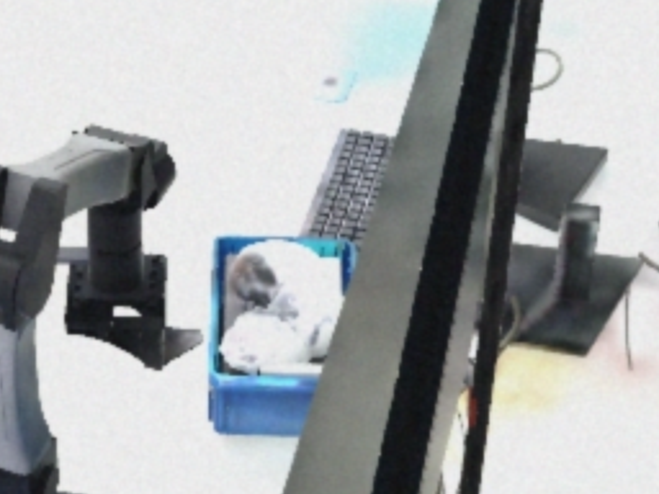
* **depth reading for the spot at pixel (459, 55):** 1.57m
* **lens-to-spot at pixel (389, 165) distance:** 1.24m
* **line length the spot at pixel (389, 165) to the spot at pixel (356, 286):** 0.09m
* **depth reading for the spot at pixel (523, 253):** 2.93m
